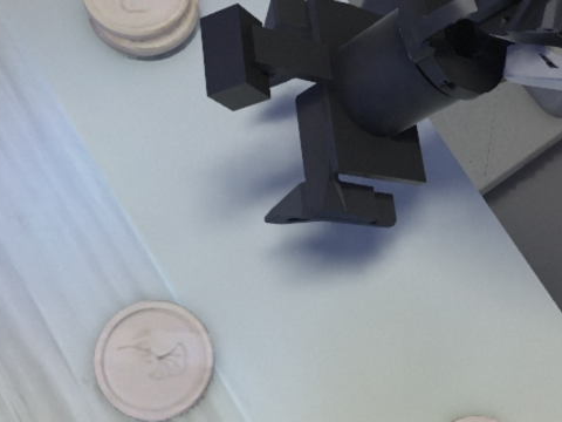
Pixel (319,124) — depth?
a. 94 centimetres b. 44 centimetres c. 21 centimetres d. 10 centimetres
b. 44 centimetres
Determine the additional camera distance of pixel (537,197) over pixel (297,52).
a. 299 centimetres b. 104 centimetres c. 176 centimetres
b. 104 centimetres
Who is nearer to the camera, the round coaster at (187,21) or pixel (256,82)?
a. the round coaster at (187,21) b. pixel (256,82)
b. pixel (256,82)
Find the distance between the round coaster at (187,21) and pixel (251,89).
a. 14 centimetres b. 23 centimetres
b. 23 centimetres
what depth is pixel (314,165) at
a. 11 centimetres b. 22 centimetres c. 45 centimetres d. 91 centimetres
c. 45 centimetres
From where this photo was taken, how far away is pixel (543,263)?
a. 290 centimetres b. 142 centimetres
b. 142 centimetres
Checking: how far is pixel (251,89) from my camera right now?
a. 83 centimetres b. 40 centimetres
b. 40 centimetres
